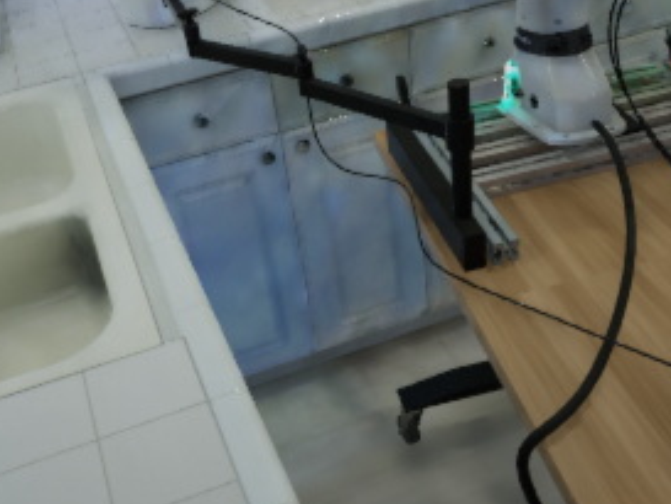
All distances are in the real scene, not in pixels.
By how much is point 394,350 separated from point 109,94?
3.532 feet

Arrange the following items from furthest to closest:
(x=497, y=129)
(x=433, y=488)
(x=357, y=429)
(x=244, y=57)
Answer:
(x=357, y=429) > (x=433, y=488) > (x=497, y=129) > (x=244, y=57)

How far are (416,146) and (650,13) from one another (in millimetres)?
909

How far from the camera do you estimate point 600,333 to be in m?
1.080

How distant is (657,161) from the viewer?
4.539 feet

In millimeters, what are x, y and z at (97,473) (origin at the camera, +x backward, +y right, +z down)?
(-826, -223, 207)

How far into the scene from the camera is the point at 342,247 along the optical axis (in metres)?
2.020

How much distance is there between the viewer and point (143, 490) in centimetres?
80.2

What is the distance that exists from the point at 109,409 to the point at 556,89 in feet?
2.769

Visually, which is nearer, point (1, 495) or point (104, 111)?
point (1, 495)

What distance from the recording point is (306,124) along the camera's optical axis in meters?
1.824

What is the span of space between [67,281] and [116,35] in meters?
0.653

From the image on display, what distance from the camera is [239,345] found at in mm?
2060

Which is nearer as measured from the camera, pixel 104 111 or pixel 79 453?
pixel 79 453

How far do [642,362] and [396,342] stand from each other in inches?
51.27

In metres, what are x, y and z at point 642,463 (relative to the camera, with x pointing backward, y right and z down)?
(-0.914, 0.319, 0.219)

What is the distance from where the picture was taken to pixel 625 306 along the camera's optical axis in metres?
1.108

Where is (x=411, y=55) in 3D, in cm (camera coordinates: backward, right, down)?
(-183.1, 15.9, -41.0)

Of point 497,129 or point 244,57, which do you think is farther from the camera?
point 497,129

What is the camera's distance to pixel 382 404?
2.140 meters

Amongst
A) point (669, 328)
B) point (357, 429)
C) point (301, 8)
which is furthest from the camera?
point (357, 429)

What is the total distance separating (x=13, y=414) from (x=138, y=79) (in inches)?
34.54

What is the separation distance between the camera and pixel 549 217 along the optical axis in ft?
4.243
